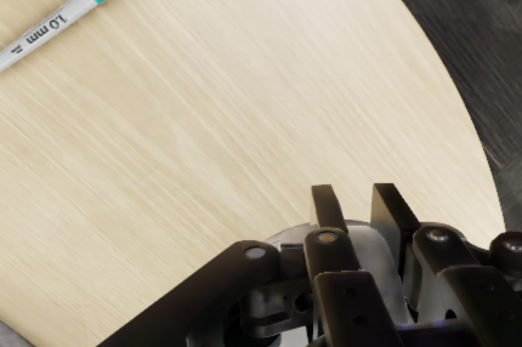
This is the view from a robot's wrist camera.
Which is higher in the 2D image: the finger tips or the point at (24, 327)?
In the 2D image, the finger tips appear higher than the point at (24, 327).
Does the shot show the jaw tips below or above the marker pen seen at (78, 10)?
The jaw tips appear below the marker pen seen at (78, 10) in the shot.
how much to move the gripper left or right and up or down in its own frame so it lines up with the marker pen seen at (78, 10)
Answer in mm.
It's 144 millimetres to the left and 60 millimetres up.
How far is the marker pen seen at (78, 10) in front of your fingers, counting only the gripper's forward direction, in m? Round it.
0.18 metres ahead.
